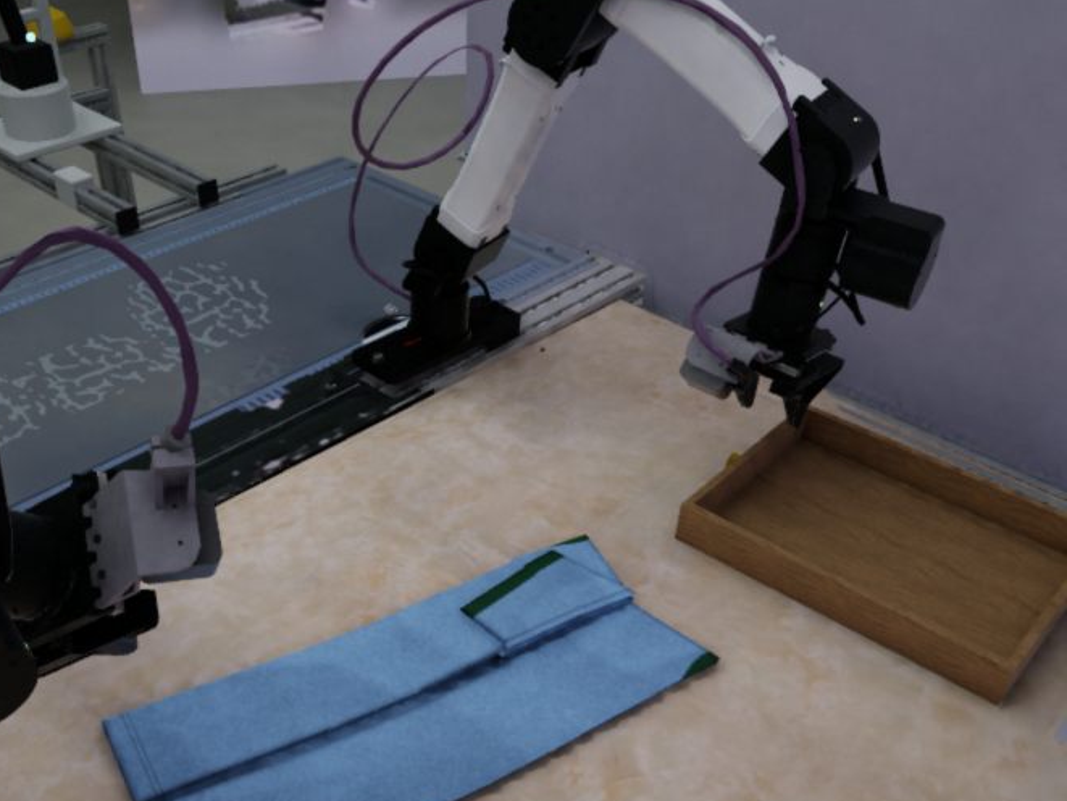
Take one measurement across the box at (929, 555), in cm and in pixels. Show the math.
True size ≈ 30.0 cm
Edges: (732, 453), (1055, 621)
Apparent size = √((1055 − 732)² + (621 − 453)²) = 364 px
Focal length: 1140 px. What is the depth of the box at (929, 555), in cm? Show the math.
Distance from the camera = focal length × true size / apparent size = 1140 × 30.0 / 364 = 94.0 cm
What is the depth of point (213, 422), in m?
1.139
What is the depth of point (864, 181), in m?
1.141
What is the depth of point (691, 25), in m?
0.882
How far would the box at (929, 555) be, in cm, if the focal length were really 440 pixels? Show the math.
Distance from the camera = focal length × true size / apparent size = 440 × 30.0 / 364 = 36.3 cm
